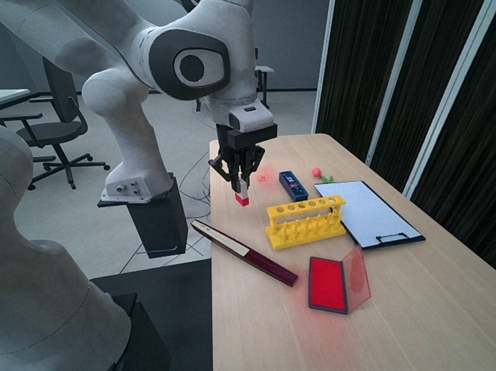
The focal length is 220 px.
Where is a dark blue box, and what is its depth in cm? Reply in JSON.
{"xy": [296, 192], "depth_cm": 72.8}
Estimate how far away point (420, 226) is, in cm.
66.3
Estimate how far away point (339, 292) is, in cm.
47.3
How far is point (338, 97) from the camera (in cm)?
143.5
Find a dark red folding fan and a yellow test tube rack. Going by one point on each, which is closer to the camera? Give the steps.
Dark red folding fan: pixel (257, 262), depth ~ 51.9 cm
Yellow test tube rack: pixel (288, 235), depth ~ 59.5 cm
Comparison: 51.9 < 59.5
Answer: dark red folding fan
